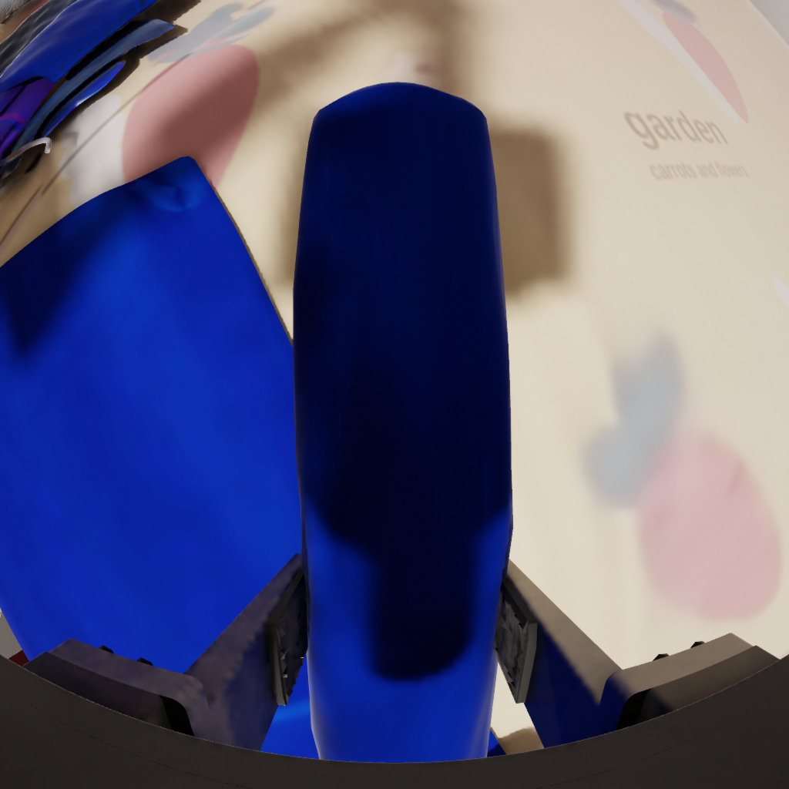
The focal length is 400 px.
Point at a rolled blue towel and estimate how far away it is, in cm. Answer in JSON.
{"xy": [430, 270], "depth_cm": 9.0}
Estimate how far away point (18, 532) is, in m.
0.17
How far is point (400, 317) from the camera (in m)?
0.09
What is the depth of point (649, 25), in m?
0.26
